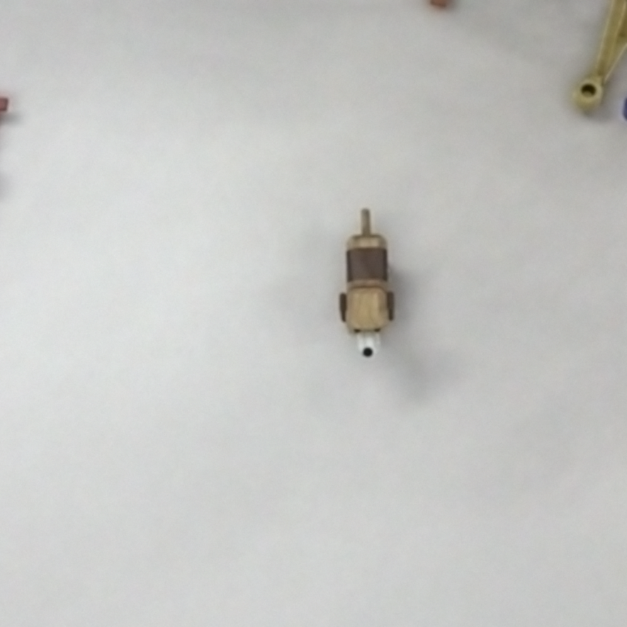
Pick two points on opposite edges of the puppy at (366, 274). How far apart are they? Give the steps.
Actual span ≈ 7.3 cm
Edges: (366, 208), (366, 356)
Span in the image = 356 − 208 = 148 px
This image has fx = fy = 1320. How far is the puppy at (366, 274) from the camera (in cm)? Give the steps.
Depth = focal length × actual span ÷ span in the image = 1320 × 7.3 ÷ 148 = 65.1 cm
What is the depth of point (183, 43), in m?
0.721
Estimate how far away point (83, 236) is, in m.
0.690
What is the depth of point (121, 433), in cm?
65.3
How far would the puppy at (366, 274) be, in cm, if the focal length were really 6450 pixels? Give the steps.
Depth = focal length × actual span ÷ span in the image = 6450 × 7.3 ÷ 148 = 318.1 cm
